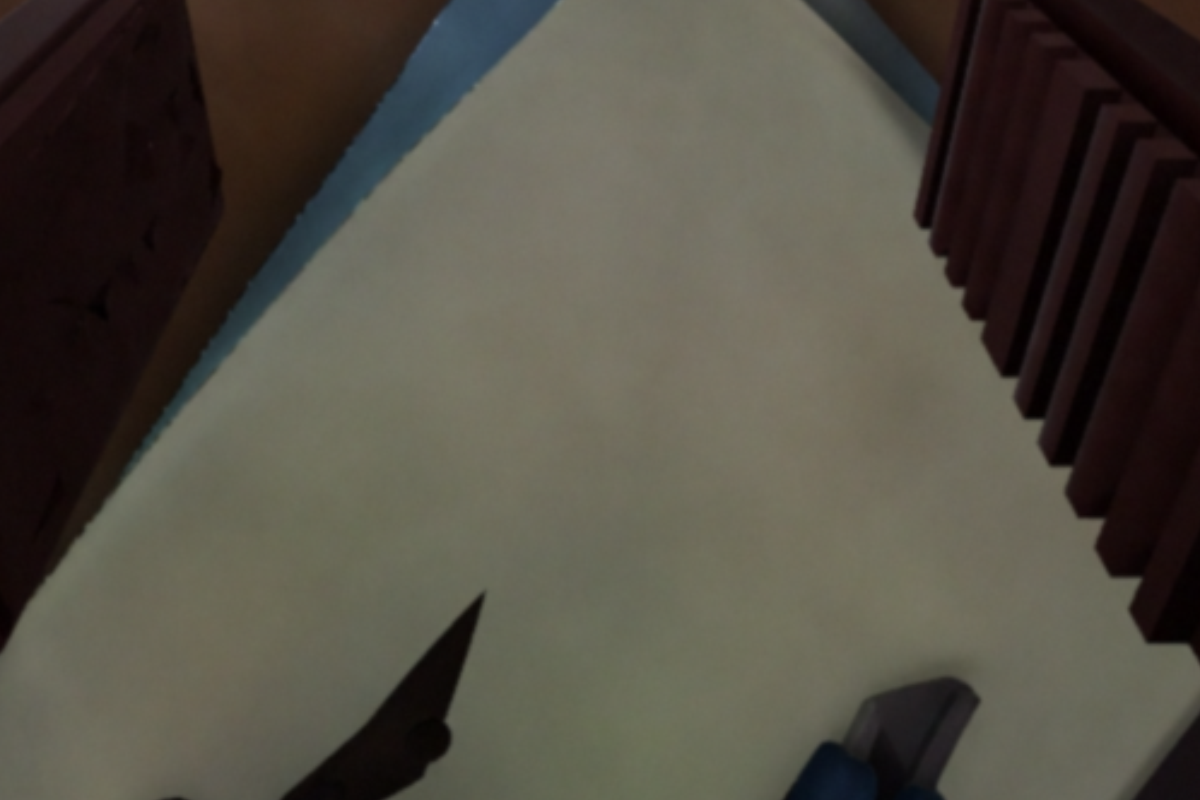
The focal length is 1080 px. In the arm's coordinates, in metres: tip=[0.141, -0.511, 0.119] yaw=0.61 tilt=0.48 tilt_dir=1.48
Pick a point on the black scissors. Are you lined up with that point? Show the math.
Black scissors: at (420, 709)
Where the gripper would land: (381, 55)
Offset right in the picture ≈ 0.001 m
Offset up in the picture ≈ -0.105 m
Picture right, in the arm's axes = (cos(yaw), sin(yaw)) = (cos(0.61), sin(0.61)) = (0.820, 0.573)
Picture up, in the arm's axes = (-sin(yaw), cos(yaw)) = (-0.573, 0.820)
Move = offset right · picture right + offset up · picture up = 0.001 · (0.820, 0.573) + (-0.105) · (-0.573, 0.820) = (0.061, -0.086) m
Target = tip + move = (0.141, -0.511) + (0.061, -0.086) = (0.202, -0.597) m
Length of the move = √(0.061² + (-0.086)²) = 0.105 m
Lined up (within 0.02 m)? 0.105 ≥ 0.02, so no
